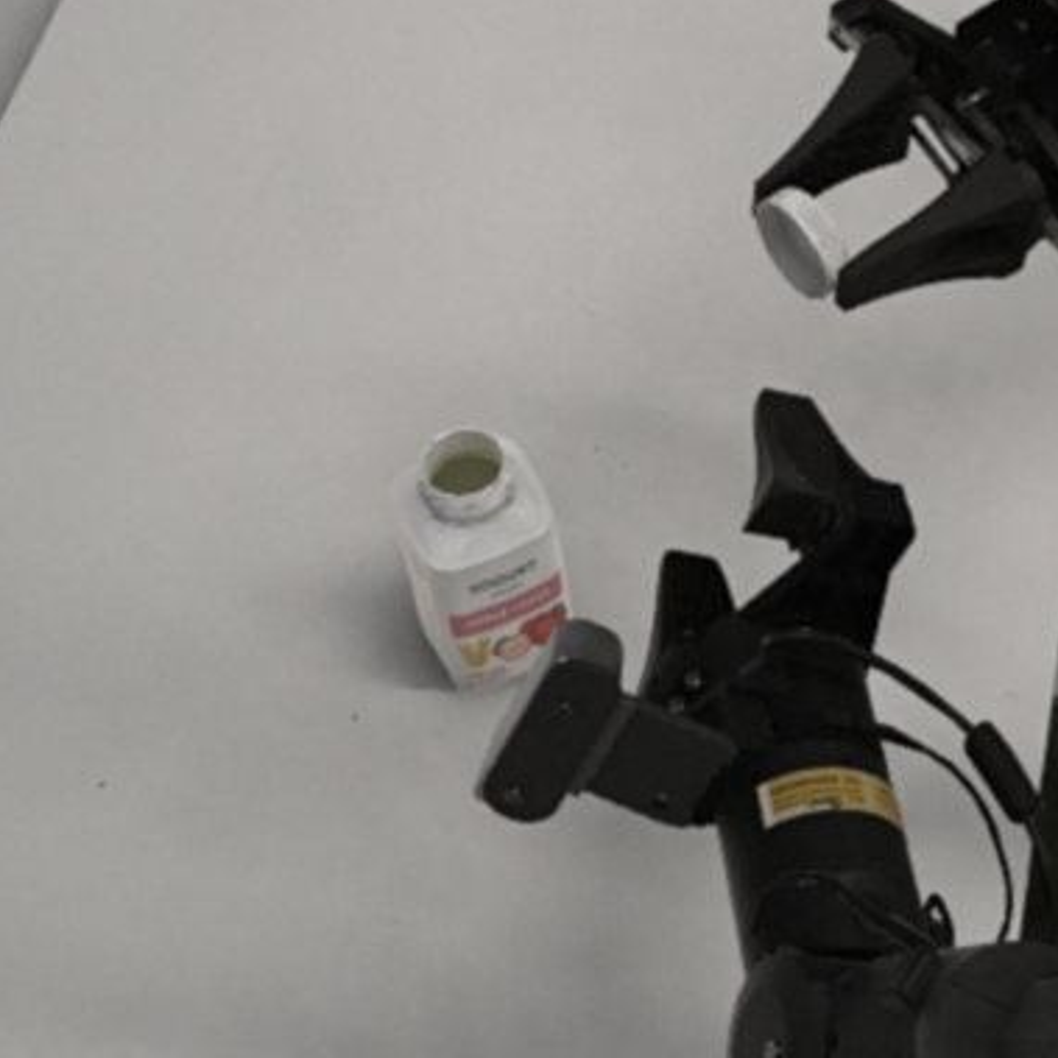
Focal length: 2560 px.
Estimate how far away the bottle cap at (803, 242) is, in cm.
89.1
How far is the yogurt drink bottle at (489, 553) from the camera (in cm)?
108.5
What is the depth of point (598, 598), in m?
1.127
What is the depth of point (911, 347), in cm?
120.6
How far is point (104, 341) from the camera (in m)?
1.228
